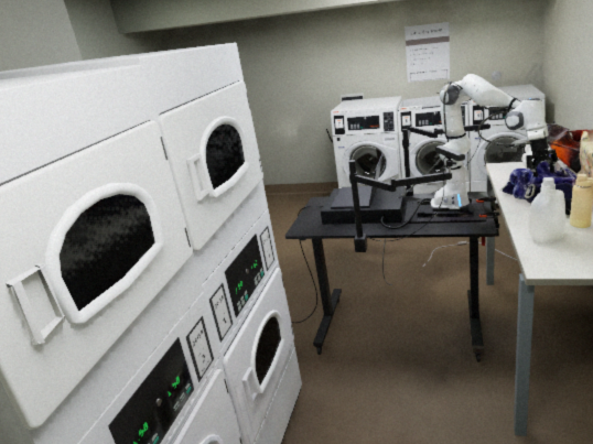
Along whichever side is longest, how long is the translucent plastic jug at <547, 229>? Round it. About 0.3 meters
